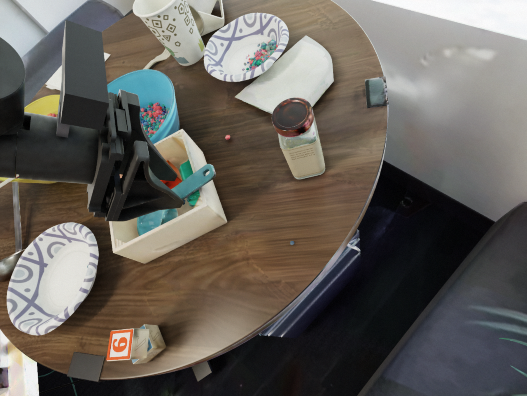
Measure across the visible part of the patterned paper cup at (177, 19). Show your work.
True span ≈ 7.3 cm
Opposite edges: (157, 38), (189, 9)
Apparent span = √((189 − 157)² + (38 − 9)²) = 43 px
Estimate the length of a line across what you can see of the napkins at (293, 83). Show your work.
True span ≈ 13.4 cm
Opposite edges: (263, 110), (329, 53)
Apparent span = √((329 − 263)² + (110 − 53)²) = 87 px
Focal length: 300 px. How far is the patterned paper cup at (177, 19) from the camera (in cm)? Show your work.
Depth = focal length × true span / apparent span = 300 × 7.3 / 43 = 50.9 cm
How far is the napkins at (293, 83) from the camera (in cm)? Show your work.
Depth = focal length × true span / apparent span = 300 × 13.4 / 87 = 46.2 cm
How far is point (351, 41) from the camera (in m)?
0.476
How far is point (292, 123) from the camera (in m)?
0.312
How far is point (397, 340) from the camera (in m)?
1.174
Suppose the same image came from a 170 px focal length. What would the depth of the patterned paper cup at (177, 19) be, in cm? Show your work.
Depth = focal length × true span / apparent span = 170 × 7.3 / 43 = 28.9 cm
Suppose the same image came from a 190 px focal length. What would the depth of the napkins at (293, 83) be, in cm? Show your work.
Depth = focal length × true span / apparent span = 190 × 13.4 / 87 = 29.3 cm
